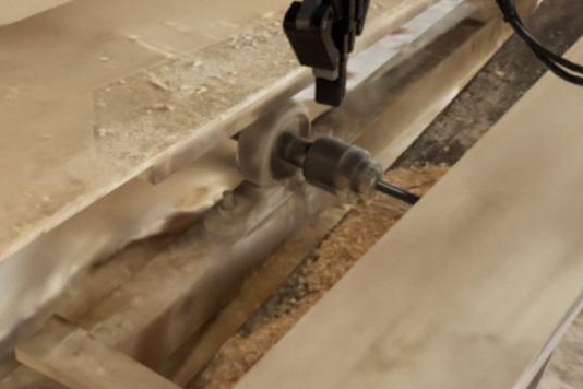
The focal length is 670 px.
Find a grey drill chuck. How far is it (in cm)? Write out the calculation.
Pixel: (343, 163)
Opposite edges: (336, 196), (356, 146)
Size in the image = sqrt((356 - 336)**2 + (196 - 146)**2) = 54 px
Actual size ~ 5.3 cm
Depth = focal length * actual size / size in the image = 670 * 5.3 / 54 = 65.8 cm
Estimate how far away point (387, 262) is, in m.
0.55
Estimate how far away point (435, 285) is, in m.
0.53
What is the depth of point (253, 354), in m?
0.56
